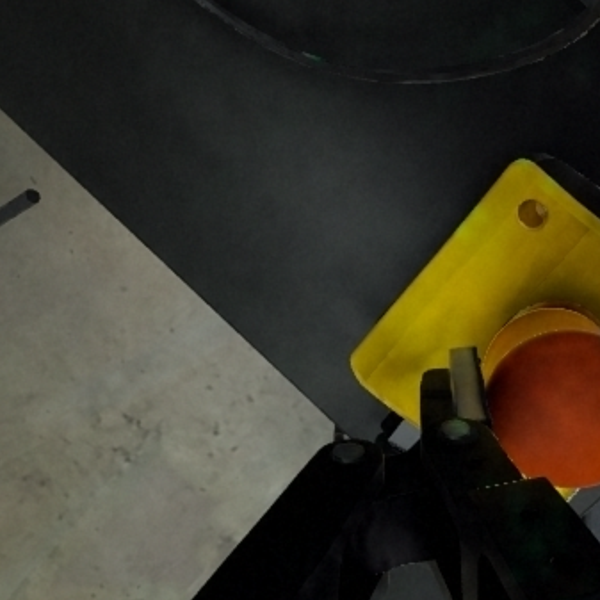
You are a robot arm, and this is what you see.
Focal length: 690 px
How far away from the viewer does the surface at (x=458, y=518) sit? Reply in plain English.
In this image, the depth of the surface at (x=458, y=518) is roughly 3.9 inches.
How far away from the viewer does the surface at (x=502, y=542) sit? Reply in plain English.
In this image, the depth of the surface at (x=502, y=542) is roughly 3.3 inches.
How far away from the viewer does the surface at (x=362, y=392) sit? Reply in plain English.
In this image, the depth of the surface at (x=362, y=392) is roughly 9.9 inches.
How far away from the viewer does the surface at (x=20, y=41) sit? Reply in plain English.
In this image, the depth of the surface at (x=20, y=41) is roughly 9.9 inches.
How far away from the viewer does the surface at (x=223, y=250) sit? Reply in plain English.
In this image, the depth of the surface at (x=223, y=250) is roughly 9.9 inches.
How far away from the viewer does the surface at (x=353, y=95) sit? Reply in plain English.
In this image, the depth of the surface at (x=353, y=95) is roughly 9.2 inches.
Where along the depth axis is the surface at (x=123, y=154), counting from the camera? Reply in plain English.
The distance from the camera to the surface at (x=123, y=154) is 9.9 inches.
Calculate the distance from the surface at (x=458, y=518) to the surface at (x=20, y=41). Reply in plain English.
The surface at (x=458, y=518) and the surface at (x=20, y=41) are 8.9 inches apart.
